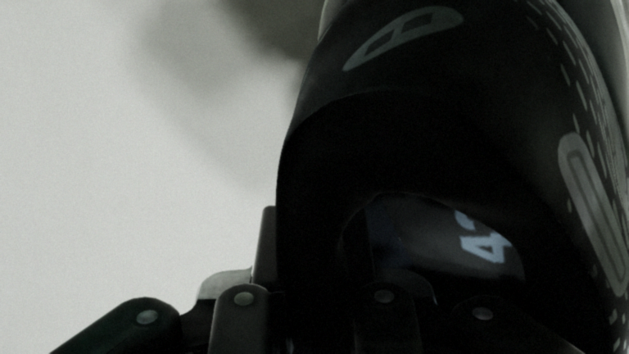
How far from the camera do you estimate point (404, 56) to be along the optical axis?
0.112 m

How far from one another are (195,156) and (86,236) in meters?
0.081

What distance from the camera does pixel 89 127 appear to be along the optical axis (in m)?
0.305

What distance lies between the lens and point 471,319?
0.128 m

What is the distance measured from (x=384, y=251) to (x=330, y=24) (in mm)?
81

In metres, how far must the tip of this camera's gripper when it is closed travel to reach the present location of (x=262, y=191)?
0.116

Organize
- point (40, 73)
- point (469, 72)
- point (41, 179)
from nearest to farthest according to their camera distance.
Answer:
1. point (469, 72)
2. point (40, 73)
3. point (41, 179)

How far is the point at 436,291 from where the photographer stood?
0.213 meters

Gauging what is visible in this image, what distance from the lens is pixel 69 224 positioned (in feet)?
1.092

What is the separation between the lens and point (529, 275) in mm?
143

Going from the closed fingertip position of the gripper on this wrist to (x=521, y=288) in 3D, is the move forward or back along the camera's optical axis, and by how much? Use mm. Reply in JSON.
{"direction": "forward", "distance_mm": 19}

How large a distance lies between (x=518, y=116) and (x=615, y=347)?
0.063 meters

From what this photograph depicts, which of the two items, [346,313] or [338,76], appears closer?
[338,76]

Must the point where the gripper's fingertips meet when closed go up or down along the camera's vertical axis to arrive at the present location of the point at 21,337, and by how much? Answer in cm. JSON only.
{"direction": "down", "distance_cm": 7.4}

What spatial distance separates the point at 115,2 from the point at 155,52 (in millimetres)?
25

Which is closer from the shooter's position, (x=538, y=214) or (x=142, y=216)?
(x=538, y=214)

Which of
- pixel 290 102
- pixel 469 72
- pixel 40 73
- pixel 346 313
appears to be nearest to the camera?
pixel 469 72

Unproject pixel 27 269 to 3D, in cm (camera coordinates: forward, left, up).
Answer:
(35.4, 15.1, -4.8)

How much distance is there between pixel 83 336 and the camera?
0.409ft

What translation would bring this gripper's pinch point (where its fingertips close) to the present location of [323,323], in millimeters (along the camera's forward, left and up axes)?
(-32, -2, -16)

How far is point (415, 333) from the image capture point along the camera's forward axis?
125 mm

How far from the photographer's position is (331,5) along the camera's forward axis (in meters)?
0.177

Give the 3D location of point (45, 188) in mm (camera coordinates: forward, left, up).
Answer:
(328, 131, -5)

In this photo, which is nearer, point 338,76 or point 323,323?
point 338,76

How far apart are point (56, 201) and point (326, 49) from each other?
233 millimetres

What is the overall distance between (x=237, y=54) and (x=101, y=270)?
14.1 centimetres

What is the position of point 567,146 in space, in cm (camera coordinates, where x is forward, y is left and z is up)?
(12.4, -4.6, 0.6)
